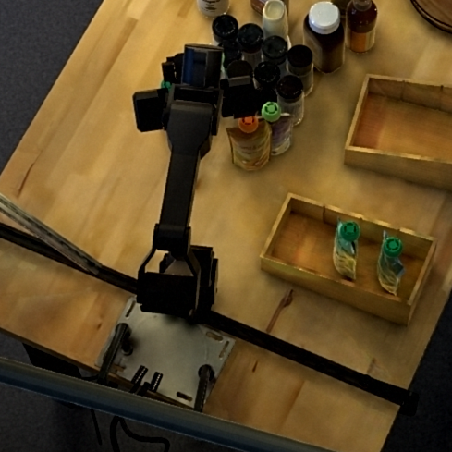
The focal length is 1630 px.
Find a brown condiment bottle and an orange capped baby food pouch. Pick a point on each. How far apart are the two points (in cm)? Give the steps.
Brown condiment bottle: at (355, 22), depth ≈ 275.3 cm
Orange capped baby food pouch: at (252, 150), depth ≈ 267.9 cm
Gap in the image plane ≈ 27.0 cm
Depth gap = 275.3 − 267.9 = 7.4 cm
Distance = √(gap in the image plane² + depth gap²) = √(27.0² + 7.4²) = 28.0 cm
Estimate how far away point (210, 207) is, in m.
2.719
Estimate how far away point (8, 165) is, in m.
2.728
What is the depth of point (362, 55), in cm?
285.7
